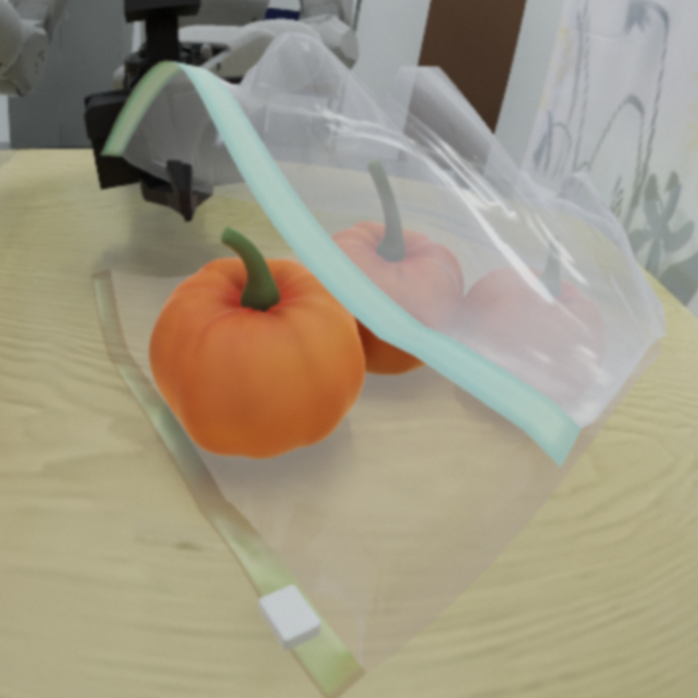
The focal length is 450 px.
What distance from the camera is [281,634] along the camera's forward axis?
0.264ft

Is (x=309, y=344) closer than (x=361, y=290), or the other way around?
(x=361, y=290)

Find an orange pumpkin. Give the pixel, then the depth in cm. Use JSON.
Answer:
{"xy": [231, 382], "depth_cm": 13.3}

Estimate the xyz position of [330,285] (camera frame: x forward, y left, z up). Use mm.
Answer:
(62, 3, 9)

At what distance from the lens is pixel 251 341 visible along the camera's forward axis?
0.443 ft

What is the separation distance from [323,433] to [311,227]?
9.8 centimetres

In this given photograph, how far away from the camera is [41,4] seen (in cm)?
42.0

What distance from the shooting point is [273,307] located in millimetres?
153

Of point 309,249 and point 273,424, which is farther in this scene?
point 273,424

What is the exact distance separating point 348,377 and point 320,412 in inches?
0.61

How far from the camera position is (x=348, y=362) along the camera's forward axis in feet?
0.50

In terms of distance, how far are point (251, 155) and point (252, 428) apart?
8.7cm

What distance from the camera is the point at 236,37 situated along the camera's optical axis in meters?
0.33

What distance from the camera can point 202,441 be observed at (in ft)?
0.47

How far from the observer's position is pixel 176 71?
12.5 centimetres

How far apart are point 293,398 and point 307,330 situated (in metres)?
0.02

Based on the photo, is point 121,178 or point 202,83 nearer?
point 202,83

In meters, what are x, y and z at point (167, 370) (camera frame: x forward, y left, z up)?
(0.144, 0.061, -0.008)
